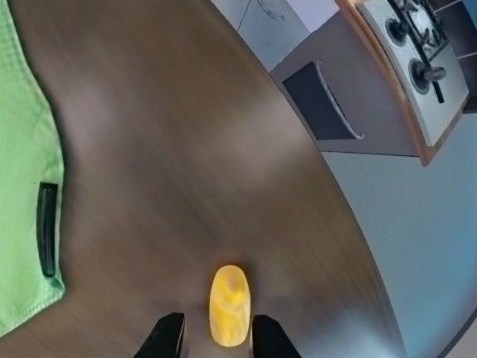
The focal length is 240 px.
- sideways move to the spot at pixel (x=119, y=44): left 5 centimeters
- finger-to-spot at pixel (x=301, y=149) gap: 10 centimeters
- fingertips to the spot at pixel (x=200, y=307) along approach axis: 1 centimeter
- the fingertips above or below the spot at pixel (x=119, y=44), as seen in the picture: below
